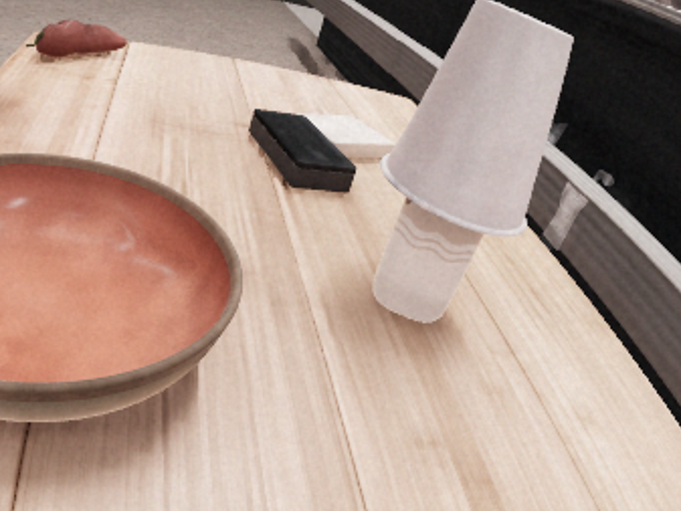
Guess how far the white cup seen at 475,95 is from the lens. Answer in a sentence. The white cup seen at 475,95 lies at roughly 0.337 metres from the camera.
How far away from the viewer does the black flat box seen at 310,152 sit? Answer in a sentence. The distance from the camera to the black flat box seen at 310,152 is 0.557 metres.
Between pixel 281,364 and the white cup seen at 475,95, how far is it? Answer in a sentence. Pixel 281,364 lies at a distance from the white cup seen at 475,95 of about 0.187 metres.
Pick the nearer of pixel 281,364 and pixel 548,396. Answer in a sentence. Comparing pixel 281,364 with pixel 548,396, the nearer to the camera is pixel 281,364.
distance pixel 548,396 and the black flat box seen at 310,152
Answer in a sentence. The vector from pixel 548,396 to the black flat box seen at 310,152 has a length of 0.298 metres.
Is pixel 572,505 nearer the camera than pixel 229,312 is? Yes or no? No.
